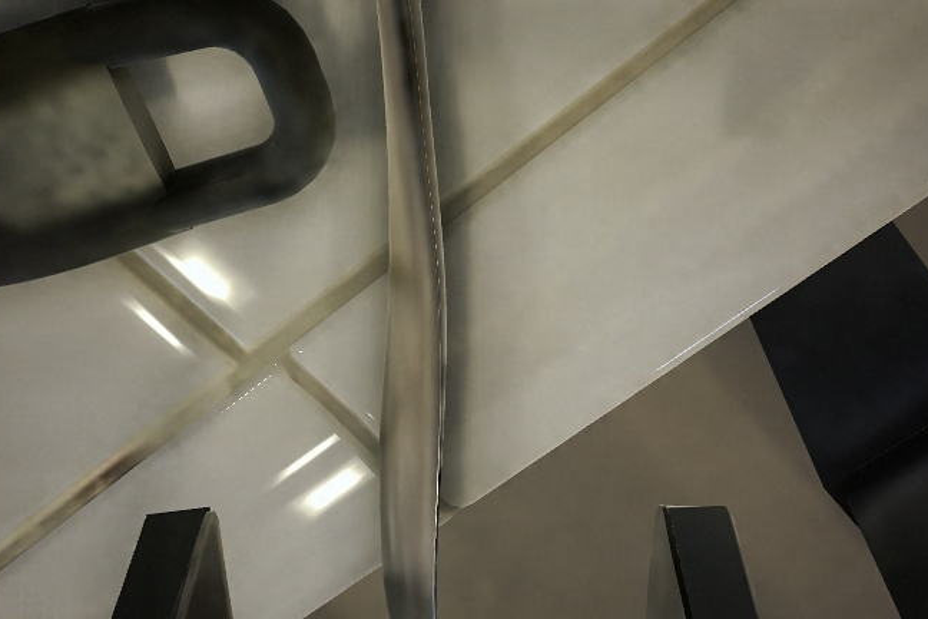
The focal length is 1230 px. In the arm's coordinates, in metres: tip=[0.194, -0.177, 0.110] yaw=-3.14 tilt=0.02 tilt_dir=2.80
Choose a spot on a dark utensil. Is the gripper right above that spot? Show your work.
Dark utensil: pixel (73, 166)
Spot straight below the gripper: (439, 361)
Gap right in the image ~ -0.039 m
Gap up in the image ~ 0.031 m
Image right, in the arm's axes = (cos(yaw), sin(yaw)) = (cos(-3.14), sin(-3.14)) = (-1.000, -0.002)
Image up, in the arm's axes = (-sin(yaw), cos(yaw)) = (0.002, -1.000)
Move = gap right * image right + gap up * image up = -0.039 * (-1.000, -0.002) + 0.031 * (0.002, -1.000) = (0.039, -0.031) m
Target = tip + move = (0.194, -0.177) + (0.039, -0.031) = (0.233, -0.208) m
Distance to move = sqrt(0.039**2 + (-0.031)**2) = 0.050 m
Lined up (within 0.02 m)? 0.050 >= 0.02, so no
